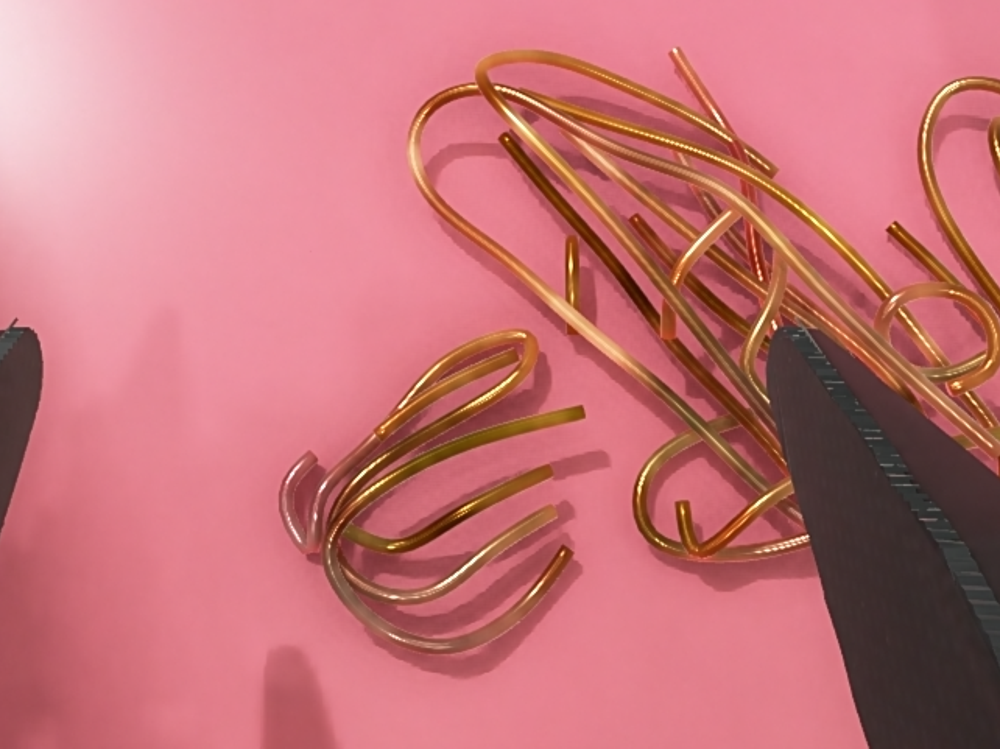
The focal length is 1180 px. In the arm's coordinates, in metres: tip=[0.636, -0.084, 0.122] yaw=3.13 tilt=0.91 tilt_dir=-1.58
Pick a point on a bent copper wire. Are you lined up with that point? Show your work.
Bent copper wire: pixel (974, 369)
Where the gripper would land, going straight down: (404, 406)
Error right in the image: about 0.064 m
Error up in the image: about 0.003 m
Image right, in the arm's axes = (cos(yaw), sin(yaw)) = (cos(3.13), sin(3.13)) = (-1.000, 0.012)
Image up, in the arm's axes = (-sin(yaw), cos(yaw)) = (-0.012, -1.000)
Move = error right * image right + error up * image up = 0.064 * (-1.000, 0.012) + 0.003 * (-0.012, -1.000) = (-0.064, -0.002) m
New position = tip + move = (0.636, -0.084) + (-0.064, -0.002) = (0.572, -0.086) m
Length of the move = sqrt((-0.064)^2 + (-0.002)^2) = 0.064 m
Lined up (within 0.02 m)? 0.064 >= 0.02, so no
